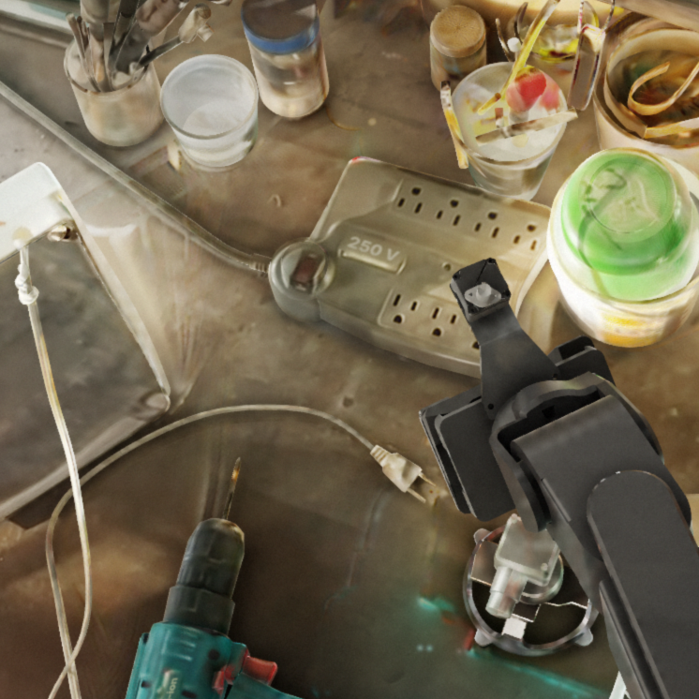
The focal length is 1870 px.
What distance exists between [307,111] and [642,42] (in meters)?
0.24

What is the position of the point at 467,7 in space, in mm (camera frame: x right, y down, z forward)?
(81, -235, 1279)

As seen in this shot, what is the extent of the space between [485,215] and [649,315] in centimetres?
14.0

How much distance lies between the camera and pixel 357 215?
4.128 feet

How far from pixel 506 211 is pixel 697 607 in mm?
450

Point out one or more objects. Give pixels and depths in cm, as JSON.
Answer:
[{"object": "translucent cup", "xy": [220, 106], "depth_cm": 133.3}, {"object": "green container", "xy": [623, 231], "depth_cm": 112.9}]

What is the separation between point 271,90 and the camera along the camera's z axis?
51.17 inches

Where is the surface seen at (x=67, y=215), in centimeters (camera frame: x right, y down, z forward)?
(-15.5, -7.3, 102.8)

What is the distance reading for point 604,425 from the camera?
37.29 inches

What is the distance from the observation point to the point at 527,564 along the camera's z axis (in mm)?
1117

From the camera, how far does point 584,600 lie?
1.15 metres

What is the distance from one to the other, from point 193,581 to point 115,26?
14.84 inches

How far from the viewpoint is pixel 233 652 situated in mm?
1146

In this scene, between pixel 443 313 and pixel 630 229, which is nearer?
pixel 630 229

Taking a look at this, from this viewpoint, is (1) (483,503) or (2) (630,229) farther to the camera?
(2) (630,229)

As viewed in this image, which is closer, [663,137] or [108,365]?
[108,365]

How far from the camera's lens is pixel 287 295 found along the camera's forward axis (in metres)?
1.24

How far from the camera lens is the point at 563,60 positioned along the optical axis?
123.3 cm
